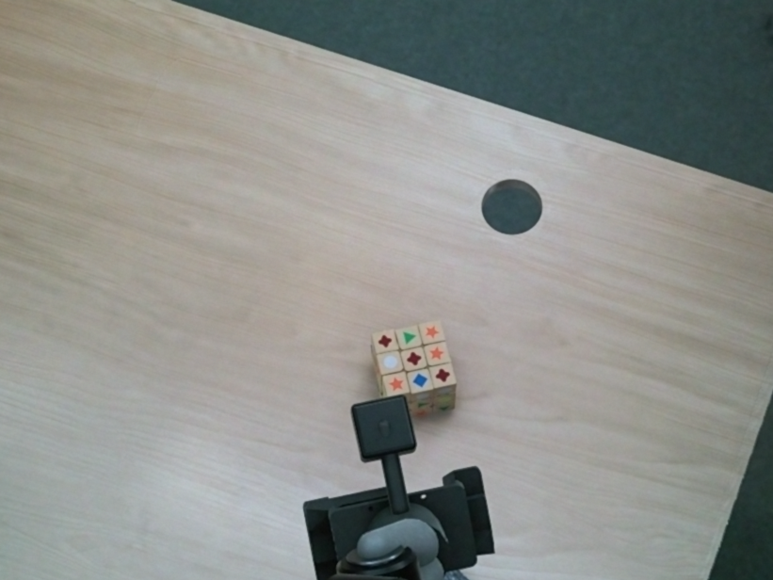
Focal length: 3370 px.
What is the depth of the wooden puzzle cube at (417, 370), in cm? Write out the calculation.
True span: about 6.4 cm
Edges: (376, 378), (451, 364)
Apparent span = sqrt((451 - 376)^2 + (378 - 364)^2) = 76 px
Distance from the camera = focal length * true span / apparent span = 3370 * 6.4 / 76 = 283.8 cm
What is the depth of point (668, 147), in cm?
355.9
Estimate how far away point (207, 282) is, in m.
2.766
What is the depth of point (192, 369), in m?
2.737
